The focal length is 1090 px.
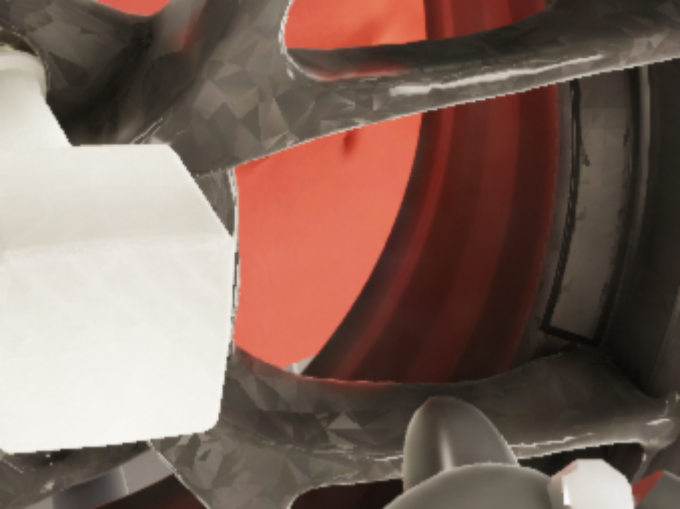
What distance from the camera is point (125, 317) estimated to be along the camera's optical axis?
0.592 feet

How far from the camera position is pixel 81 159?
0.199m

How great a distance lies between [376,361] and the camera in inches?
18.55

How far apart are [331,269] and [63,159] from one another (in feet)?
3.228

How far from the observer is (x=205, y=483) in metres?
0.298

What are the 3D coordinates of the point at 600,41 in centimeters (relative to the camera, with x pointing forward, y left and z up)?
(28.3, -6.1, 5.1)

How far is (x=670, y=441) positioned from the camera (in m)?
0.346

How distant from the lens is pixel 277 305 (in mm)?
1160

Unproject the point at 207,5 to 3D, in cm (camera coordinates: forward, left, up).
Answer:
(25.6, 3.2, 5.8)

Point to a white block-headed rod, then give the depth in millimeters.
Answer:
(69, 287), 173 millimeters

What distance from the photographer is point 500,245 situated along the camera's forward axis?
398 mm

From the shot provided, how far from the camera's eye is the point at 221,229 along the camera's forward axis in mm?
183
